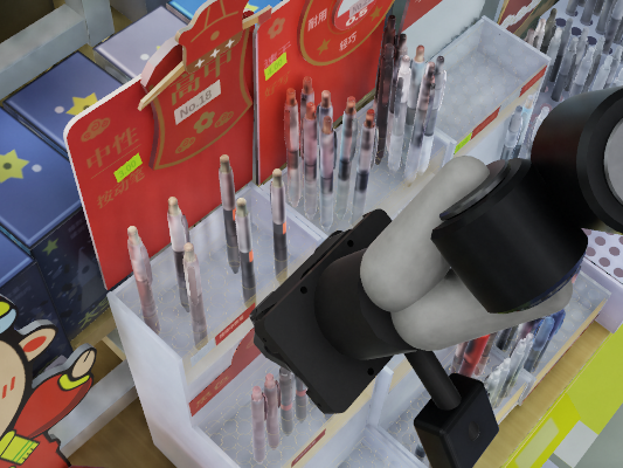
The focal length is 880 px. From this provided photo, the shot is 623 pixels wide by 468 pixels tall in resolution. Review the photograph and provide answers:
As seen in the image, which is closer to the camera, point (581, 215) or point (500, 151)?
point (581, 215)

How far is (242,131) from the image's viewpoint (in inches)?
25.59

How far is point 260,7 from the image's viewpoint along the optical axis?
2.340ft

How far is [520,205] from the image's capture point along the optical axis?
0.374m

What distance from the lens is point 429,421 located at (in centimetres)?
46.6

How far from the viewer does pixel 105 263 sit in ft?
2.054

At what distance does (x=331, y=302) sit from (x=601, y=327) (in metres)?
0.648

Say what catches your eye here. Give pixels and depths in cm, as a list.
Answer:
- clear pen (191, 257): 56.9 cm

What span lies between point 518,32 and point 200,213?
1.337 ft

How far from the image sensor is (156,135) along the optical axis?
0.562 m

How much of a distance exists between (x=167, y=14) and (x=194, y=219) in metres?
0.166

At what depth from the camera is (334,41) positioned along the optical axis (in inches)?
25.57

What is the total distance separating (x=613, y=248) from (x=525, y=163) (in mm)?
631

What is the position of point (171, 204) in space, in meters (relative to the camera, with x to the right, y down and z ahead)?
(-0.092, -0.020, 0.582)

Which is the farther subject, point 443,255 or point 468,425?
point 468,425

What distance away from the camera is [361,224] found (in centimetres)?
48.5

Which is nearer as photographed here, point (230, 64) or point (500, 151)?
point (230, 64)

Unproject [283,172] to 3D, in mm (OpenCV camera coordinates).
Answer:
(-23, -50, 720)
